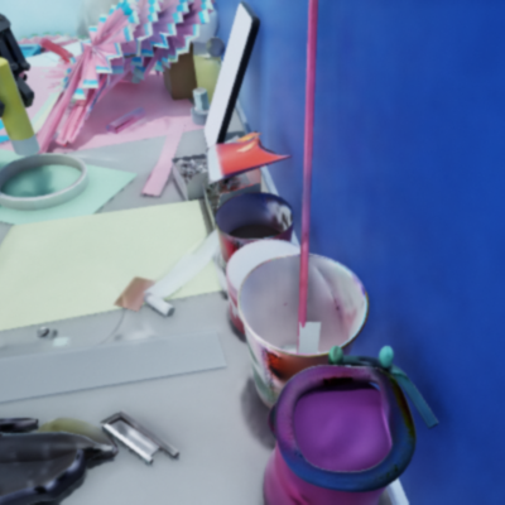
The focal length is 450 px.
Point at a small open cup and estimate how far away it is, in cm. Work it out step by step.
Position in the image: (277, 222)
Edges: (218, 237), (291, 206)
Size in pixels = √((291 - 218)² + (237 - 206)²) = 79 px
Real size ≈ 6.6 cm
Depth = focal length × real size / size in pixels = 450 × 6.6 / 79 = 37.6 cm
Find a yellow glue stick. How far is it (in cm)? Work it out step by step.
Position in the image: (24, 140)
Edges: (6, 96), (28, 155)
Size in pixels = √((28 - 6)² + (155 - 96)²) = 63 px
Real size ≈ 5.4 cm
Depth = focal length × real size / size in pixels = 450 × 5.4 / 63 = 38.6 cm
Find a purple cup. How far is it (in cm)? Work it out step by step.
Position in the image: (322, 452)
Edges: (267, 425), (436, 425)
Size in pixels = 436 - 267 = 169 px
Real size ≈ 7.1 cm
Depth = focal length × real size / size in pixels = 450 × 7.1 / 169 = 18.9 cm
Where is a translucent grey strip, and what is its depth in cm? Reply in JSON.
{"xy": [51, 378], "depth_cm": 29.2}
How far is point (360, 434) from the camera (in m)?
0.19
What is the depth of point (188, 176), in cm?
44.8
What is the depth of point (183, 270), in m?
0.37
